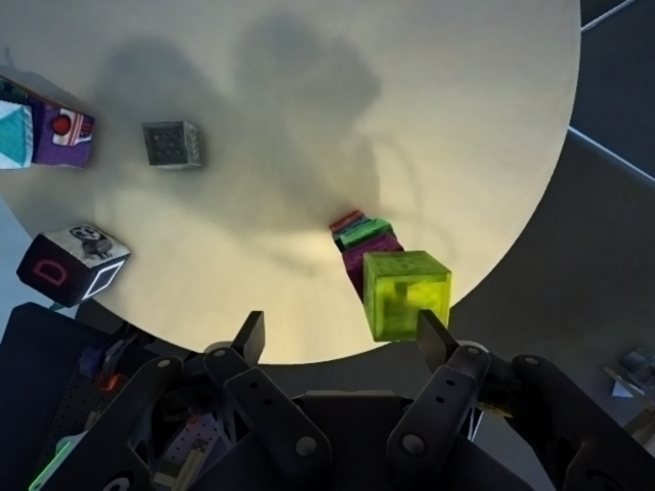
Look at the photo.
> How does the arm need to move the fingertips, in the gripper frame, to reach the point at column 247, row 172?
The move is 135 mm to the left, 96 mm up and 293 mm forward.
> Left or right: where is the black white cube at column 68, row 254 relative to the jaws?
From what I can see, left.
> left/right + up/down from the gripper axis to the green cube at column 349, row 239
The in-plane displacement from the gripper axis to the green cube at column 349, row 239 amounts to 18 mm to the right and 15 mm up.
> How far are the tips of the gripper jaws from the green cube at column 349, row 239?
That's about 159 mm.
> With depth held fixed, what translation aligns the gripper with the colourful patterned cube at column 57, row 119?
347 mm to the left and 158 mm up.
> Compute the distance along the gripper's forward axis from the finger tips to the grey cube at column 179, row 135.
Estimated 238 mm.
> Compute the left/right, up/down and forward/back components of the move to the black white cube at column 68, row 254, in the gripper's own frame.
In the gripper frame, the offset from the fingertips to the black white cube at column 68, row 254 is 355 mm to the left, 13 mm down and 201 mm forward.
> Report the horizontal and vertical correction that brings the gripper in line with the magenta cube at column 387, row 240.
Move the gripper 53 mm to the right and 23 mm up.
